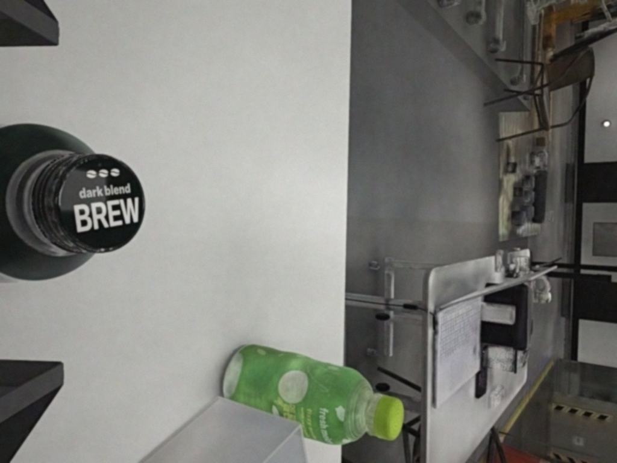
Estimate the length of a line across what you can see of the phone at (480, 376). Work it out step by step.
Real size ~ 15.4 cm
Opposite edges: (480, 397), (482, 346)
Size in pixels = sqrt((482 - 480)**2 + (397 - 346)**2) = 51 px
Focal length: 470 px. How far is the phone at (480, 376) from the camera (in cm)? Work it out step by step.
Depth = focal length * real size / size in pixels = 470 * 15.4 / 51 = 141.9 cm
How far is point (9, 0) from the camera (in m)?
0.115
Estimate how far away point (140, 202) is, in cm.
19.0
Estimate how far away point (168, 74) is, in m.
0.361
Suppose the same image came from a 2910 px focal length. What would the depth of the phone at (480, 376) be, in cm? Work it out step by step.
Depth = focal length * real size / size in pixels = 2910 * 15.4 / 51 = 878.7 cm
